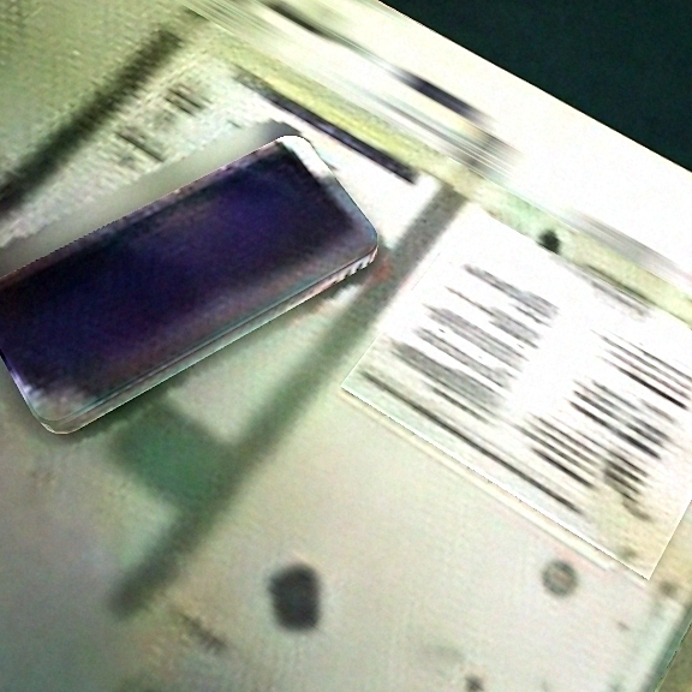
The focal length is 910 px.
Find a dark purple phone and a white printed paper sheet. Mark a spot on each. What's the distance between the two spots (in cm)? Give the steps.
Dark purple phone: at (188, 305), depth ≈ 29.4 cm
White printed paper sheet: at (499, 399), depth ≈ 29.6 cm
Gap in the image plane ≈ 10.6 cm
Depth gap = 29.6 − 29.4 = 0.2 cm
Straight-line distance = √(gap in the image plane² + depth gap²) = √(10.6² + 0.2²) = 10.6 cm
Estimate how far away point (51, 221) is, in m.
0.317
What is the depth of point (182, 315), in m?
0.293
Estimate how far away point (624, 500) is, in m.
0.284
